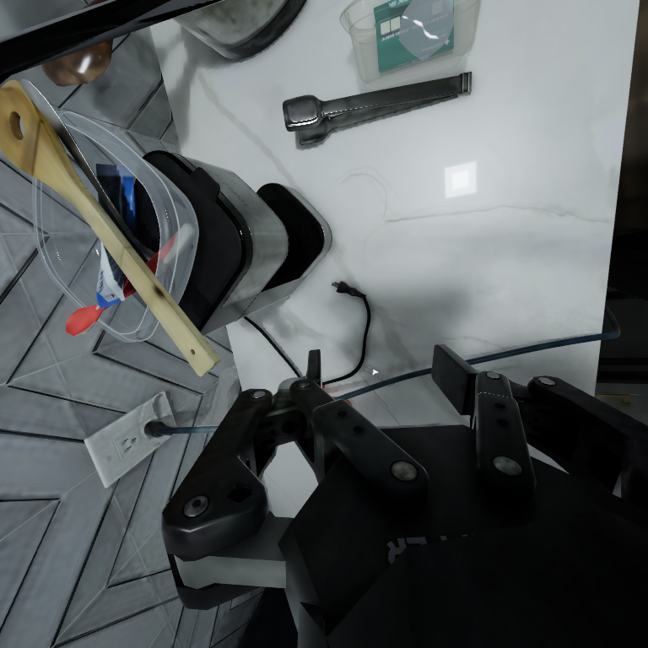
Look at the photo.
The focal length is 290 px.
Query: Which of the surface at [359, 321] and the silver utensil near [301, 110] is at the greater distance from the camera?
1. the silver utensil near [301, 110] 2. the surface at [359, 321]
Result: 2. the surface at [359, 321]
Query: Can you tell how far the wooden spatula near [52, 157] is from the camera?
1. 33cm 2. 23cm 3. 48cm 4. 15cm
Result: 2. 23cm
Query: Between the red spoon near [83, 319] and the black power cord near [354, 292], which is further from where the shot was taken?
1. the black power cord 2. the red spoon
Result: 1. the black power cord
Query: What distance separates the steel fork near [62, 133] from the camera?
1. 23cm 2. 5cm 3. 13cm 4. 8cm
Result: 1. 23cm
